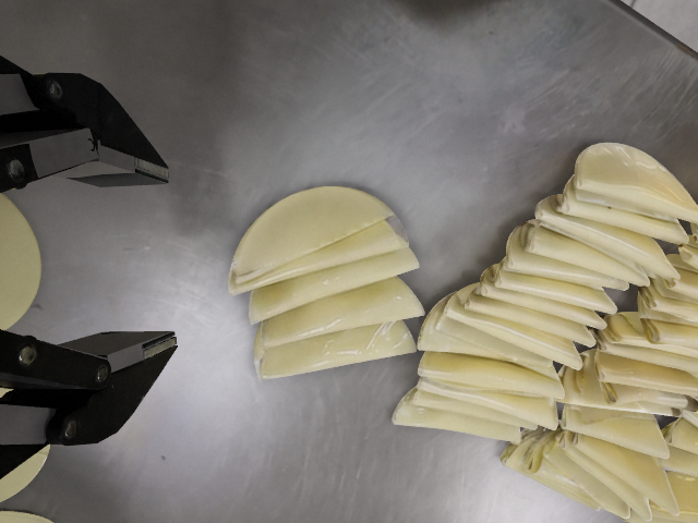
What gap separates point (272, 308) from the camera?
0.736 feet

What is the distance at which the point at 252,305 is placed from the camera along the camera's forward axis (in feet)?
0.742

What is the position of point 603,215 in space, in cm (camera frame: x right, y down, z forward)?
(14.0, -2.6, 23.4)

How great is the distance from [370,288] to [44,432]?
0.534 ft

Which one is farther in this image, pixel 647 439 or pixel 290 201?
pixel 647 439

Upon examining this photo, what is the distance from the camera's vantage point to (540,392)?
251mm

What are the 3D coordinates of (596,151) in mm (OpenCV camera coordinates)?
(144, -64, 248)

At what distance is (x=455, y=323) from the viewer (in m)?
0.244

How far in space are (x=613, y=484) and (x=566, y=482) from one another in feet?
0.094

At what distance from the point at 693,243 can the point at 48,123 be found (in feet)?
1.077

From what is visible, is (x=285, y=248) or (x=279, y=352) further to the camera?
(x=279, y=352)

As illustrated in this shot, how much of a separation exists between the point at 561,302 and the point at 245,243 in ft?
0.592

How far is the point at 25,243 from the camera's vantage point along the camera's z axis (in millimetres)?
212

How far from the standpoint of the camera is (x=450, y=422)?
0.869ft

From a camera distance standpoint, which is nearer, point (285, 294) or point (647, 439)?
point (285, 294)

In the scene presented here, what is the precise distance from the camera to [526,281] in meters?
0.229

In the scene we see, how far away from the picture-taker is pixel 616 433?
26.8 cm
